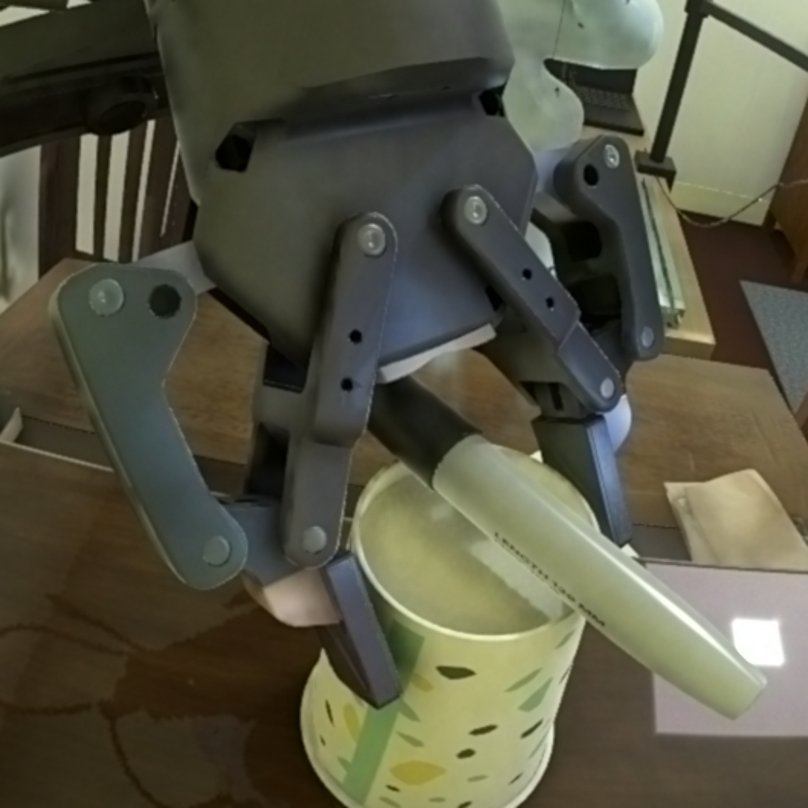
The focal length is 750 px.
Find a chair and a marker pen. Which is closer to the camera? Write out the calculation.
Chair: at (66, 168), depth ~ 115.0 cm
Marker pen: at (500, 486), depth ~ 16.1 cm
Depths: 16.1 < 115.0
Closer to the camera: marker pen
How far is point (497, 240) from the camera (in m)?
0.158
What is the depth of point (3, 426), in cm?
57.6
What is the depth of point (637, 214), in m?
0.190
